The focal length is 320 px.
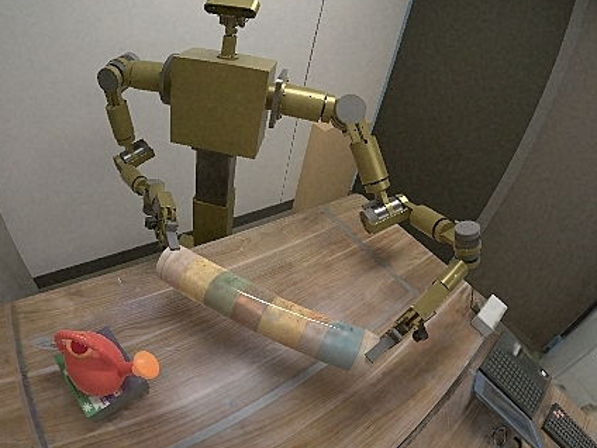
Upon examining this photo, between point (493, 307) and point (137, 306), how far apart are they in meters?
1.015

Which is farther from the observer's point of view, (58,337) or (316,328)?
(316,328)

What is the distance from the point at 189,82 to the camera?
82.7 centimetres

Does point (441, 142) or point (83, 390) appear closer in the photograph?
point (83, 390)

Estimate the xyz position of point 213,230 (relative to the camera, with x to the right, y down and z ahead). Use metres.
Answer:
(-0.333, 0.029, 1.209)

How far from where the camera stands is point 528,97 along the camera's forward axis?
4.692 feet

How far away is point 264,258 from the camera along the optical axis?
2.993ft

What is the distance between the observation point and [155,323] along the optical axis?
0.678m

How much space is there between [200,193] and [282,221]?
0.324 meters

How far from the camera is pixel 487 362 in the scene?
30.73 inches

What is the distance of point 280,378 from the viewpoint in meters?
0.650

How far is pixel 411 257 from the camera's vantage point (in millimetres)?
1037

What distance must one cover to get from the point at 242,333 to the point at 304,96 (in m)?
0.672

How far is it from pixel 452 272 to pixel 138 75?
1.058 metres

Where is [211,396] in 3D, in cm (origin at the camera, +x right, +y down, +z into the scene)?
(-18.1, 36.6, 58.4)

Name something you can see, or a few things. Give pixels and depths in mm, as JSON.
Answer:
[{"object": "multicoloured roll", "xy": [200, 286], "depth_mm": 610}, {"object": "red watering can", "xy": [99, 368], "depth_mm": 447}, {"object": "black laptop", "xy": [521, 386], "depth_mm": 714}, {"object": "black keyboard", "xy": [552, 426], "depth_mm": 593}]

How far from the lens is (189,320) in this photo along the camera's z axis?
2.326 ft

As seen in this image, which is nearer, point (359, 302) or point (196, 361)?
point (196, 361)
